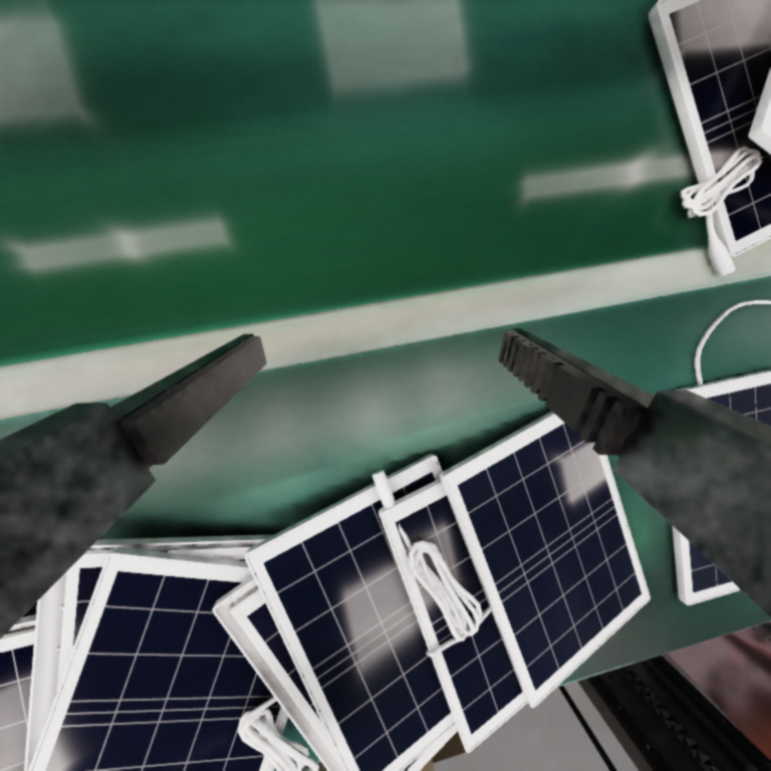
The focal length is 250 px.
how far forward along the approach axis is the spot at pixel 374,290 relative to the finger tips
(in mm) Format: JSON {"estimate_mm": 135}
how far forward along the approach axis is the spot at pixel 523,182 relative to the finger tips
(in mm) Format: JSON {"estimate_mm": 182}
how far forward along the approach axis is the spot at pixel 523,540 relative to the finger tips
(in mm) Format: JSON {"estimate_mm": 31}
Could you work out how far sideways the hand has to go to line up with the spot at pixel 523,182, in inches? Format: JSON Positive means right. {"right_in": 4.9}
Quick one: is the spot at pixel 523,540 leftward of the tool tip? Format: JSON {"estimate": false}
